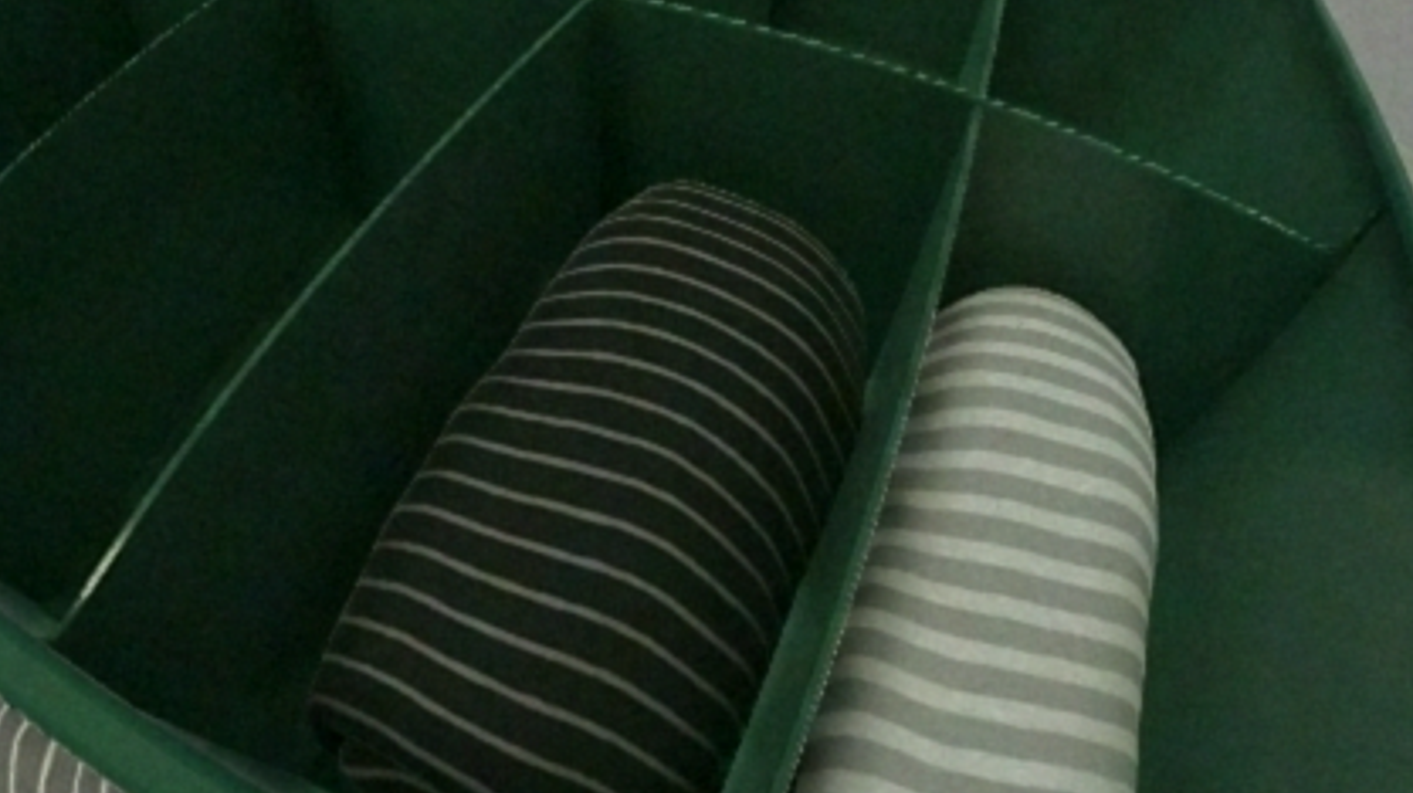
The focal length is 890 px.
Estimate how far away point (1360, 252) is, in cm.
9.7
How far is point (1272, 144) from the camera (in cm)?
13.5
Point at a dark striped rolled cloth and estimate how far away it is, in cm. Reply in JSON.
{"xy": [523, 713], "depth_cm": 8.8}
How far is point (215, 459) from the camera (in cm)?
7.7
